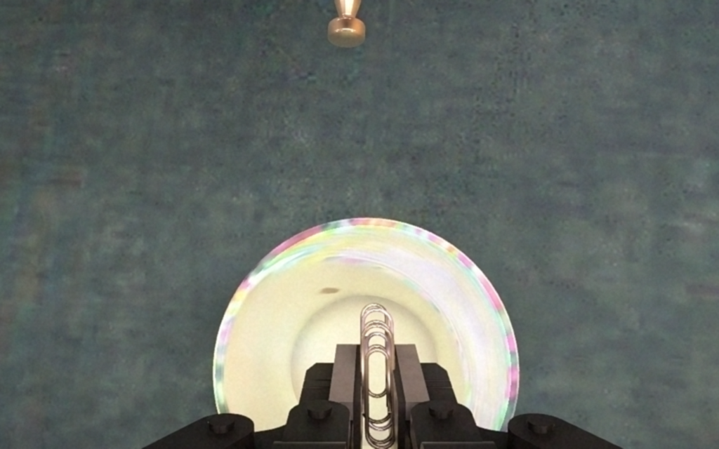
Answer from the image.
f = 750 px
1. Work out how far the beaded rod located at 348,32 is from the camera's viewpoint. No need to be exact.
22 centimetres
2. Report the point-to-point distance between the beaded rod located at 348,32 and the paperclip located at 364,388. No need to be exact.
11 centimetres
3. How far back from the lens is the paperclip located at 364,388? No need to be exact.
17 centimetres
